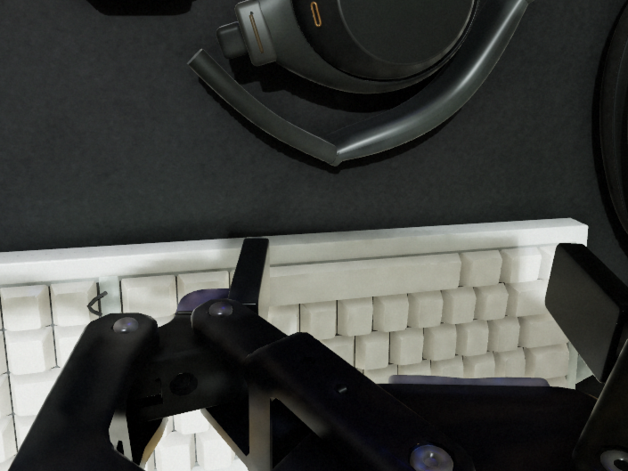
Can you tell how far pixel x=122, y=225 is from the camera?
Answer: It's 10.0 inches away.
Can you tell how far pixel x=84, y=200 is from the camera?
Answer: It's 9.6 inches away.
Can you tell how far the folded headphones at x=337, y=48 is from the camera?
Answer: It's 8.3 inches away.
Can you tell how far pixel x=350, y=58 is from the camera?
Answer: It's 8.3 inches away.
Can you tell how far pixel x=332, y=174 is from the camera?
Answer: It's 10.8 inches away.
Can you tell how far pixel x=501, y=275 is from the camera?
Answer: It's 11.6 inches away.
